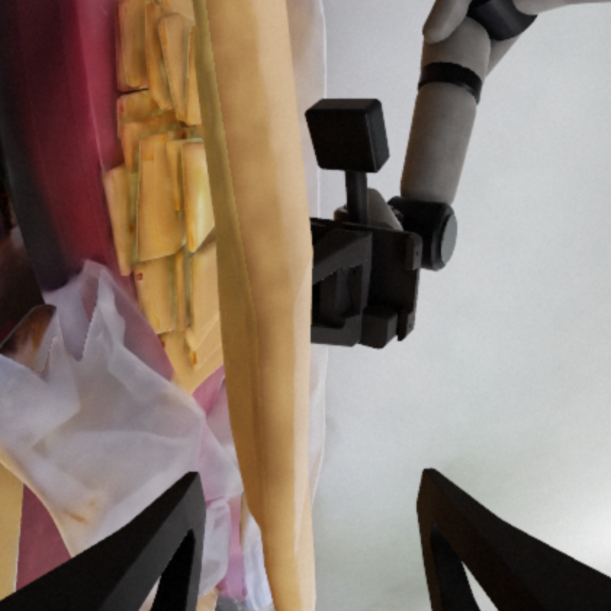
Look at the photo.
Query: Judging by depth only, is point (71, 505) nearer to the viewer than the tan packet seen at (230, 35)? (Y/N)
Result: N
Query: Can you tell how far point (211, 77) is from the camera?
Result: Depth: 8.3 centimetres.
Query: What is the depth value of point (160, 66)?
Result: The camera is 45.0 centimetres from point (160, 66).
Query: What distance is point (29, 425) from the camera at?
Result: It's 39.0 centimetres away.
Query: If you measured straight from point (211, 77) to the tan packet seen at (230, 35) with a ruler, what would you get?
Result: They're about 0.9 centimetres apart.
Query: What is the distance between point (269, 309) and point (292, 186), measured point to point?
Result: It's about 3.7 centimetres.
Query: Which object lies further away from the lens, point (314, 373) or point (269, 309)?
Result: Point (314, 373) lies farther out.
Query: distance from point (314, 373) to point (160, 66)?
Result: Somewhere around 84.4 centimetres.
